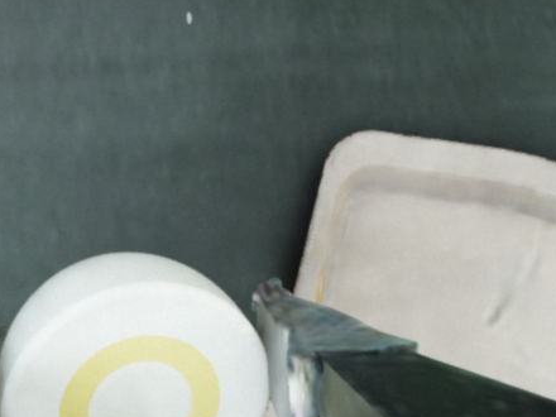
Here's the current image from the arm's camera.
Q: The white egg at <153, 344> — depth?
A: 136 millimeters
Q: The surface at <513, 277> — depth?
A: 370 millimeters
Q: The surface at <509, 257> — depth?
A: 372 millimeters
